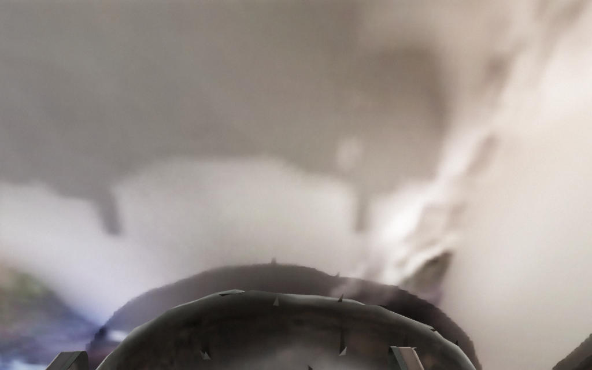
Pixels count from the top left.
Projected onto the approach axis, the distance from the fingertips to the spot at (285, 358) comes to 2.4 centimeters.
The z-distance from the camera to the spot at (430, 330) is 21.5 centimeters.
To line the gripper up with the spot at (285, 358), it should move 1.4 centimeters to the right and 1.4 centimeters down.
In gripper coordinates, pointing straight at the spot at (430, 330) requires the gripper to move down.
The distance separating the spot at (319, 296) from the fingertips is 5.9 centimeters.
